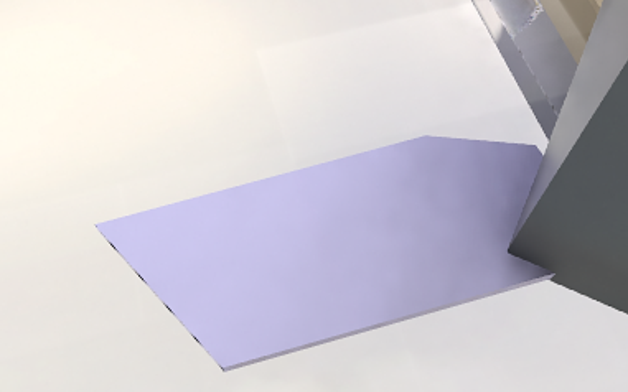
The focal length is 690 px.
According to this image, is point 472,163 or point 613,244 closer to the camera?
point 613,244

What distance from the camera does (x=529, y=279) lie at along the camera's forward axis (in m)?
0.192

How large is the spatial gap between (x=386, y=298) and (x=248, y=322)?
3.8 centimetres

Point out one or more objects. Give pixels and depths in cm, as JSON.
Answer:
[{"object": "lavender sheet", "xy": [335, 238], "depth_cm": 19.8}]

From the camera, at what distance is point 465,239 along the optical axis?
198 mm

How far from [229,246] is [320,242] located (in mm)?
26

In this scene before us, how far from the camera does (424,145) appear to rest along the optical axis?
0.701ft

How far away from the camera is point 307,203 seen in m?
0.203

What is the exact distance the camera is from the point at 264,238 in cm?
19.7

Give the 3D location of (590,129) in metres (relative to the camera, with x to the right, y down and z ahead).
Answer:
(0.058, -0.014, 0.147)

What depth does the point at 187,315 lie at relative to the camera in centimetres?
18.5

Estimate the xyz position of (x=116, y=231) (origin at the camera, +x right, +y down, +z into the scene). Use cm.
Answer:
(-5.7, 1.0, 19.8)

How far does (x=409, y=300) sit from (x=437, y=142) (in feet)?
0.174

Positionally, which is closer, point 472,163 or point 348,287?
point 348,287

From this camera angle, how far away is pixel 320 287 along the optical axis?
7.48 inches

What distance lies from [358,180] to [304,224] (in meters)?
0.022

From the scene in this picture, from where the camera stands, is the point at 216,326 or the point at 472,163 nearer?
the point at 216,326

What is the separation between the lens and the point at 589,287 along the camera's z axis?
0.628 ft
